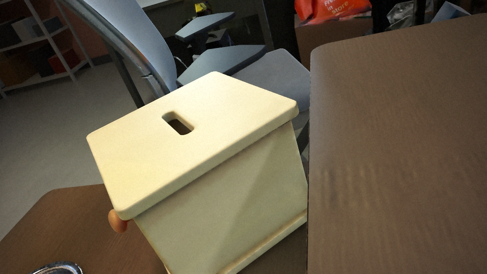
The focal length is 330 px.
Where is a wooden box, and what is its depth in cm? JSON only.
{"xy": [198, 179], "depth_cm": 23.1}
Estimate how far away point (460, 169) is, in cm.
13.5
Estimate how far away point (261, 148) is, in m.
0.251
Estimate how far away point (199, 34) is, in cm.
106.8
